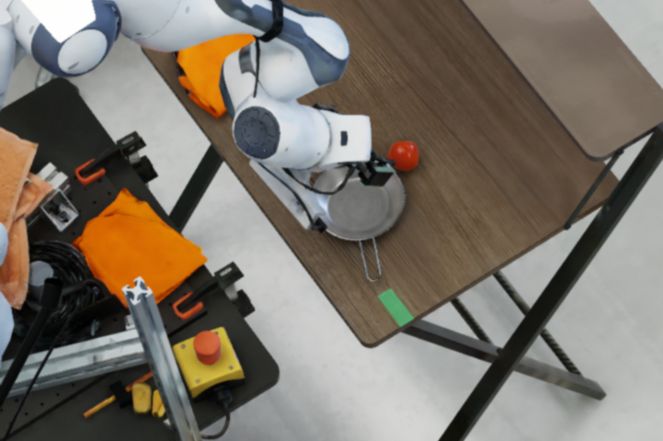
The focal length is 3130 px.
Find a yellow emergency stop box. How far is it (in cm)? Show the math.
Location: (211, 372)
Edge pixels: (184, 380), (237, 358)
Size in pixels = √((237 - 184)² + (380 - 358)²) = 57 px
True size ≈ 7.8 cm
Depth = focal length × true size / size in pixels = 3130 × 7.8 / 57 = 428.3 cm
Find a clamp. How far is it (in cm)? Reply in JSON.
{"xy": [188, 305], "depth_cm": 440.4}
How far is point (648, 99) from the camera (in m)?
4.47
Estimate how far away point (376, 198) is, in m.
4.55
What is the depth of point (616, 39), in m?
4.53
